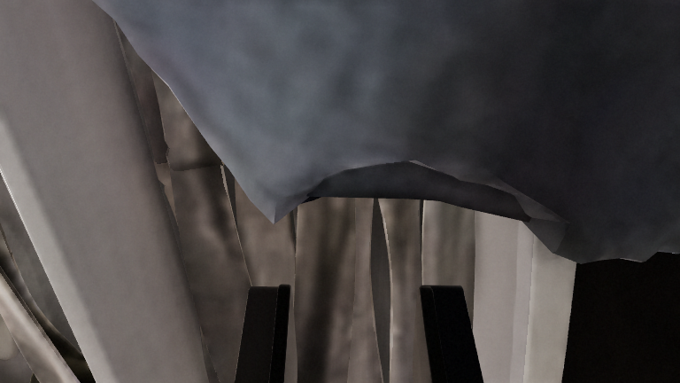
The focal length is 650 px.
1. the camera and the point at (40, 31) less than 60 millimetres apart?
nope
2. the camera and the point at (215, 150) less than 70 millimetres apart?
nope
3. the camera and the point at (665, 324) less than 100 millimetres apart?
nope
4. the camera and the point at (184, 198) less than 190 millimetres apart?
yep
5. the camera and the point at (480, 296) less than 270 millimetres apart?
yep
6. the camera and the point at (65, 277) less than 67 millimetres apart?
nope
